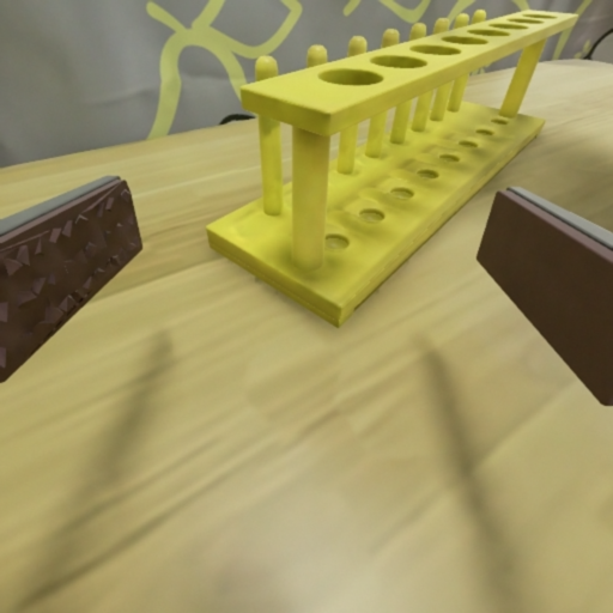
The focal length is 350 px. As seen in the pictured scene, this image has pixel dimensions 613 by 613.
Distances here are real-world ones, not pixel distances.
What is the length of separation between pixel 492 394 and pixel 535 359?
0.03 m

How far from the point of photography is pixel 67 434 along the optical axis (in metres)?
0.11

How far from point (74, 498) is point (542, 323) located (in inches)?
4.96

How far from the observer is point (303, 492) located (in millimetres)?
100

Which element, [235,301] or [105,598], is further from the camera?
[235,301]

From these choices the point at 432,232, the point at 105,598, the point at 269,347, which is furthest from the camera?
the point at 432,232

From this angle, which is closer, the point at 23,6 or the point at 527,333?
the point at 527,333

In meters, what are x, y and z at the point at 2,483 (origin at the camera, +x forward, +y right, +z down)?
(0.101, -0.087, 0.051)

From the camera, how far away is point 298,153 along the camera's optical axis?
115 millimetres

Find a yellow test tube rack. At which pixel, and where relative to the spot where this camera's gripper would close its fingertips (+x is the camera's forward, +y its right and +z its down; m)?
[382,194], offset (0.100, 0.041, -0.039)

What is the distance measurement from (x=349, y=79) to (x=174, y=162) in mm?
168

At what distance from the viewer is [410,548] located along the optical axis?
0.298 ft

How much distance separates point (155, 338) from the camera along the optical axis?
0.456ft

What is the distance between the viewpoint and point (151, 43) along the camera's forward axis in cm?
25.8

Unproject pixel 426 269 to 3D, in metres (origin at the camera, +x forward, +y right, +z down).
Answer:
(0.170, 0.058, -0.018)

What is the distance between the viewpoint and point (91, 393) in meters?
0.12

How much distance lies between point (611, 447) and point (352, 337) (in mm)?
89

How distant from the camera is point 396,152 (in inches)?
9.31
